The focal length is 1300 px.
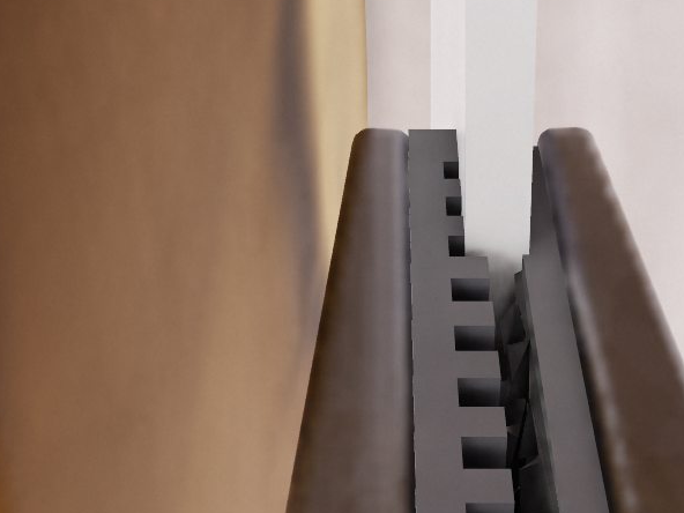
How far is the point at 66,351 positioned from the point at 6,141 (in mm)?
28

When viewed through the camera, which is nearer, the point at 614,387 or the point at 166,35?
the point at 614,387

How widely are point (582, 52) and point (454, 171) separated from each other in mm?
176

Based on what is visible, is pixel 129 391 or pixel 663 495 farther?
pixel 129 391

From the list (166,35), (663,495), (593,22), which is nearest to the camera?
(663,495)

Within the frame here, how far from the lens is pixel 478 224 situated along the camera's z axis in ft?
0.224

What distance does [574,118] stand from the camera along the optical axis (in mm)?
253

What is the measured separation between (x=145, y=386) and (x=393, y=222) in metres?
0.092

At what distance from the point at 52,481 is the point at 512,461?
0.253 feet

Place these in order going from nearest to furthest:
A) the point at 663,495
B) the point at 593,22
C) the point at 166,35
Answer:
the point at 663,495 → the point at 166,35 → the point at 593,22

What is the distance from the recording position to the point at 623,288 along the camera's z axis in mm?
65

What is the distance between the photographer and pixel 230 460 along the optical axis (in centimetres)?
19.9

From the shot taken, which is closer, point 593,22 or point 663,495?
point 663,495

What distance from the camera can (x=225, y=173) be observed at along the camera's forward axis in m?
0.177

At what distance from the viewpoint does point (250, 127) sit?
7.27 inches

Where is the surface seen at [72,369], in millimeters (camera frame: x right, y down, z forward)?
(-28, 11, 134)

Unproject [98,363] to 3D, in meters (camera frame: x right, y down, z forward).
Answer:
(-0.026, 0.011, 0.141)

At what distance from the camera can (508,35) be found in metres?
0.062

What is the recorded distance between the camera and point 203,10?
16.0 cm

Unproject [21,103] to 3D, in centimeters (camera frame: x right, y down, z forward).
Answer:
(-2.8, -1.3, 11.4)

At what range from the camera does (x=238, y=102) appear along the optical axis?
178 mm
